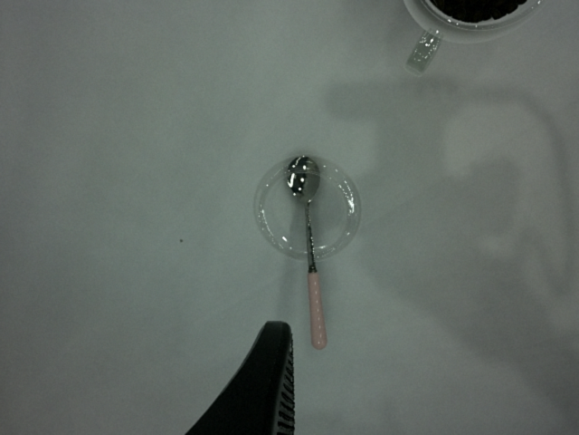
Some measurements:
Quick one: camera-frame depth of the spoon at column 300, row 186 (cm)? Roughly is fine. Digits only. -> 42
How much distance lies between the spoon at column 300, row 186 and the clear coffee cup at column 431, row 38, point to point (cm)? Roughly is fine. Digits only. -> 15
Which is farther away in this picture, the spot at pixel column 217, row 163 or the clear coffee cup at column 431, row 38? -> spot at pixel column 217, row 163
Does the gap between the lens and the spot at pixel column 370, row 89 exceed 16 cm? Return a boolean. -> True
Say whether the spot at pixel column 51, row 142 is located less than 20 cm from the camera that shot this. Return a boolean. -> False
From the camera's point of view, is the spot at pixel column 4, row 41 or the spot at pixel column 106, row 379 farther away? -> spot at pixel column 106, row 379
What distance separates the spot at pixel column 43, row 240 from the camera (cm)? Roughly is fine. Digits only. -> 48
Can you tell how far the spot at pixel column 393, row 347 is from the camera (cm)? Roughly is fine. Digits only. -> 45
